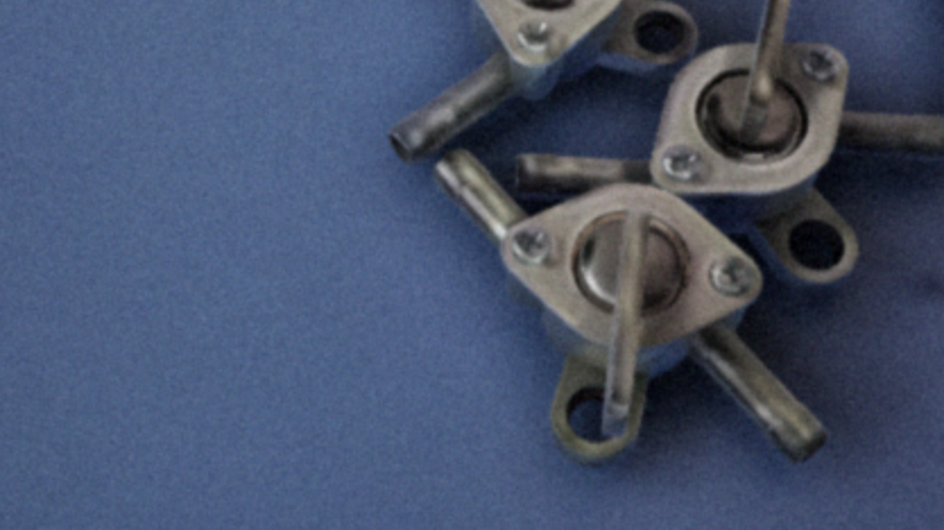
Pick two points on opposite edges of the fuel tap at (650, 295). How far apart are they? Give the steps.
True span ≈ 2.5 cm
Edges: (551, 341), (744, 253)
Apparent span = √((744 - 551)² + (341 - 253)²) = 212 px
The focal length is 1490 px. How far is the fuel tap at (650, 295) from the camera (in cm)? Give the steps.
Distance = focal length · true span / apparent span = 1490 · 2.5 / 212 = 17.6 cm
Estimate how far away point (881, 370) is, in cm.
18.2
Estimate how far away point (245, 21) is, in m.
0.205
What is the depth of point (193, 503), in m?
0.172
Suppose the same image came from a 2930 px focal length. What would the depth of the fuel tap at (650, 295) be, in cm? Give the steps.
Distance = focal length · true span / apparent span = 2930 · 2.5 / 212 = 34.6 cm
